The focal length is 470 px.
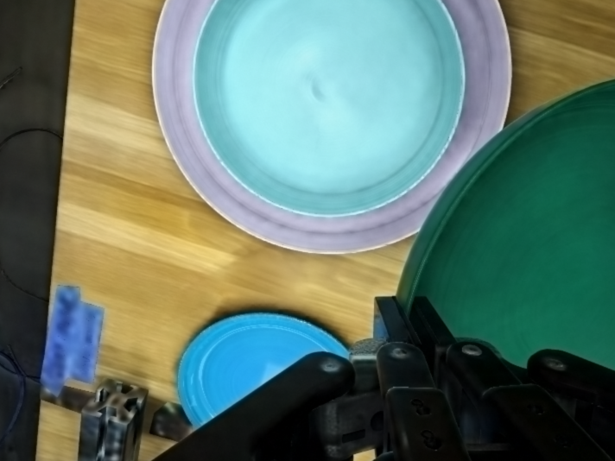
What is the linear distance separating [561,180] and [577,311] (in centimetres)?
5.9

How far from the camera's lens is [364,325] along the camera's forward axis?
1.376 feet

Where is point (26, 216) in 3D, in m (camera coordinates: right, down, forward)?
(-0.744, -0.041, 1.270)

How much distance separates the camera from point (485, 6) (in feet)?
0.96

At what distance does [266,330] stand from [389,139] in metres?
0.20

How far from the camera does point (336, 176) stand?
0.36m

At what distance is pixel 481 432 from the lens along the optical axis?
10.5cm

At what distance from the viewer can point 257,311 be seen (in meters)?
0.43

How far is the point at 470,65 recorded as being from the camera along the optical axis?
31.7 centimetres

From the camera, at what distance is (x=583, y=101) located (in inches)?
6.63

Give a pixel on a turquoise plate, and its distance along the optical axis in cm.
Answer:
(329, 29), 31.6 cm

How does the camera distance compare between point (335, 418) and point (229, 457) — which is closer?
point (229, 457)

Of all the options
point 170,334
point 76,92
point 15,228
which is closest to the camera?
point 76,92

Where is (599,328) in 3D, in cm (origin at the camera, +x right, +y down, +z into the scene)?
(12.7, 4.2, 20.9)

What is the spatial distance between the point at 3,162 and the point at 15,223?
168 millimetres

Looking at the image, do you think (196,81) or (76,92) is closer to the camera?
(196,81)

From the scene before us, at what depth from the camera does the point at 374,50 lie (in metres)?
0.32

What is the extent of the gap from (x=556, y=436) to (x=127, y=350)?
440mm
